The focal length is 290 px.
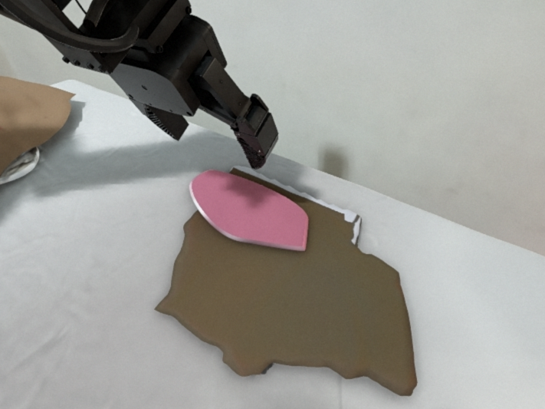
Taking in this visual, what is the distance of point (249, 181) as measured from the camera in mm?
382

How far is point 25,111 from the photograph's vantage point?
1.331ft

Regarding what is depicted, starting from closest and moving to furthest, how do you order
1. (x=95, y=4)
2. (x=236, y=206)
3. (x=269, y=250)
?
1. (x=95, y=4)
2. (x=269, y=250)
3. (x=236, y=206)

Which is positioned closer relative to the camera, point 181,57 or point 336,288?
point 181,57

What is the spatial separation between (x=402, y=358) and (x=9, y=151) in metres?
0.519

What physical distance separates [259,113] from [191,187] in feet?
0.572

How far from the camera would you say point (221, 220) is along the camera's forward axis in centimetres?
33.2

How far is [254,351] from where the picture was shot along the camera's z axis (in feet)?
0.801

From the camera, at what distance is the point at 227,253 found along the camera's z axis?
1.012ft

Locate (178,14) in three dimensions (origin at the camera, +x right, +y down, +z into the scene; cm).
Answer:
(-6.4, -12.6, 18.1)

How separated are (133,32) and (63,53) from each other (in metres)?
0.049

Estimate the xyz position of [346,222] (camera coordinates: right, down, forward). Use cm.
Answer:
(8.4, 2.1, 35.6)

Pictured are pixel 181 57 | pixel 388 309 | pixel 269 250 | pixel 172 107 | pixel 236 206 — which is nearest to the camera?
pixel 181 57

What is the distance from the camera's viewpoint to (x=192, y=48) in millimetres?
189

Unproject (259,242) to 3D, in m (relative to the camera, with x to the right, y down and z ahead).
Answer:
(-0.017, 0.041, 0.316)

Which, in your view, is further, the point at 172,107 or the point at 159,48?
the point at 172,107

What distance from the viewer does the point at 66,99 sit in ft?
1.521

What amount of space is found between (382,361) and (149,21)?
0.305 metres

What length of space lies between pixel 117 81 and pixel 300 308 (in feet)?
0.835

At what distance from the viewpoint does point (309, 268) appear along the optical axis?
1.004ft

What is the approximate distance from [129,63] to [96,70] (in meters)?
0.031

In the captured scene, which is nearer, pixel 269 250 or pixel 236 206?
pixel 269 250

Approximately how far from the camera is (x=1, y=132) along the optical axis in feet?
1.196
